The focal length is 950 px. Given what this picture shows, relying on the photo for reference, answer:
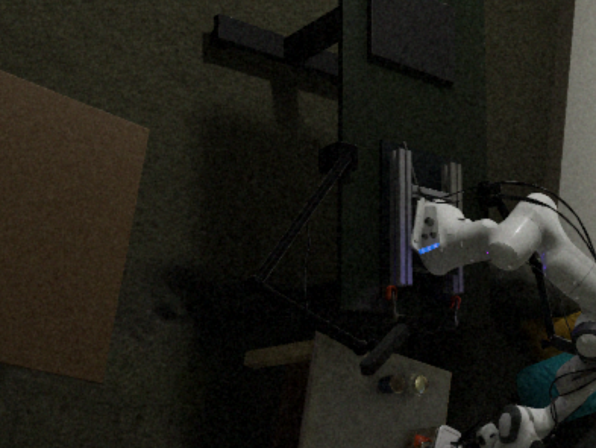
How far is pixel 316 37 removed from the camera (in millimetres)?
3280

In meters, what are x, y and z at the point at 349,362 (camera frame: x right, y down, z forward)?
(0.157, 0.423, 2.882)

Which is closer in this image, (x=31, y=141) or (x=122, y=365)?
(x=31, y=141)

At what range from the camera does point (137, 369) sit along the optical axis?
2964 millimetres

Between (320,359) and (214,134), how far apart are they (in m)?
0.924

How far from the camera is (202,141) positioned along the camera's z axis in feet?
10.741

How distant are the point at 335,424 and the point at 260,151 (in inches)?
42.16

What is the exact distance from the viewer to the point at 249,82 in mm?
3439

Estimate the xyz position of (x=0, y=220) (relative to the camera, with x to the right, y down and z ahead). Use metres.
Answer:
(-0.613, -0.003, 2.057)

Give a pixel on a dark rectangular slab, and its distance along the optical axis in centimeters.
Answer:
[405,37], 283.0 centimeters

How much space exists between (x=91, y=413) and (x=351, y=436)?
2.531 ft

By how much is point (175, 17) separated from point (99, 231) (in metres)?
1.338

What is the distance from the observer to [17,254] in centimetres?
206.1

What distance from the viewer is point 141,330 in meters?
3.001

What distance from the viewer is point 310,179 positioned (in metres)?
3.510

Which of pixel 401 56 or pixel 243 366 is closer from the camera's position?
pixel 401 56

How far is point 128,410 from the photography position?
2918mm
